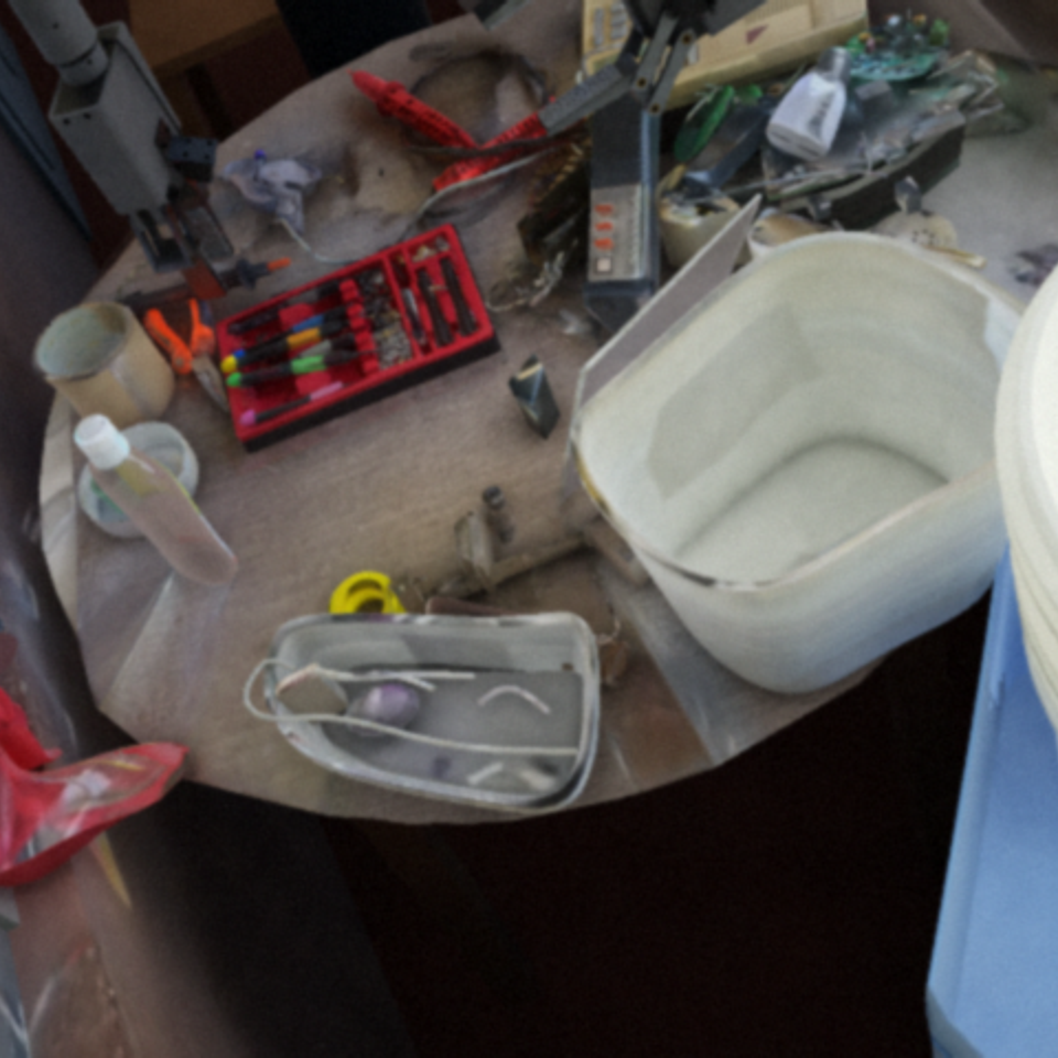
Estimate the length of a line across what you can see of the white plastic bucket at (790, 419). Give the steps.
Real span ≈ 22.7 cm
Edges: (721, 284), (964, 610)
Span in the image = sqrt((964 - 721)^2 + (610 - 284)^2) = 407 px
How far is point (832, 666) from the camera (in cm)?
72.7
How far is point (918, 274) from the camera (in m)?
0.708
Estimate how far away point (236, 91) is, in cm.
263.1
